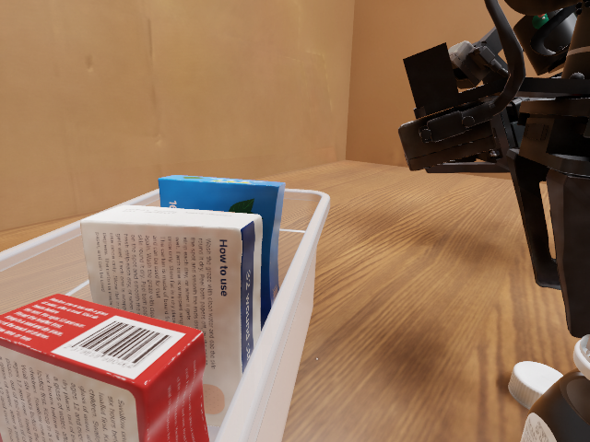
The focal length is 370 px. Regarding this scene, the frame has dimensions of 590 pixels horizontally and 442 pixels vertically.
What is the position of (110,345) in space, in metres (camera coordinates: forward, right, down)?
(0.113, -0.057, 0.038)

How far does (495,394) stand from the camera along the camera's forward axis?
22.3 cm

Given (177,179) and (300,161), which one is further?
(300,161)

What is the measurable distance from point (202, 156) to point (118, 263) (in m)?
0.56

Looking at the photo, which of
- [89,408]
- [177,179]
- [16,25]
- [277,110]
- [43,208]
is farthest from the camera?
[277,110]

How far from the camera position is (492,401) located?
0.715 feet

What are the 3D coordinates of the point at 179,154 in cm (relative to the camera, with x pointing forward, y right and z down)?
(66.7, -21.0, -12.1)

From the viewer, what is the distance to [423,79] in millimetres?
166

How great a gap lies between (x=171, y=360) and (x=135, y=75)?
0.58 meters

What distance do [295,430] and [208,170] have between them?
1.968 ft

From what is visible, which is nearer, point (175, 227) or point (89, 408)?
point (89, 408)

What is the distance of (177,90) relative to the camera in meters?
0.64

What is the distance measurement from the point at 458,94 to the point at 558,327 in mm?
237

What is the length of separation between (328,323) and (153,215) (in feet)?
0.55

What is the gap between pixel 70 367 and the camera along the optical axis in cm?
10.6

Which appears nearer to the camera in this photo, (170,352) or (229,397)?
(170,352)

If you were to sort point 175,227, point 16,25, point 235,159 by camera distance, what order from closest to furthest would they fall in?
point 175,227, point 16,25, point 235,159

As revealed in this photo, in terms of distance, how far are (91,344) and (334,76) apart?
102.9 centimetres

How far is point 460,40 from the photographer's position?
90.7 cm

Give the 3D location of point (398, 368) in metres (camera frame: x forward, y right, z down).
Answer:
(0.242, 0.068, 0.097)

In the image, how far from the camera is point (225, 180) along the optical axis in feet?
0.81

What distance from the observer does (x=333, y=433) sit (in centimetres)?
19.3

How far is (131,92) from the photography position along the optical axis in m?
0.57
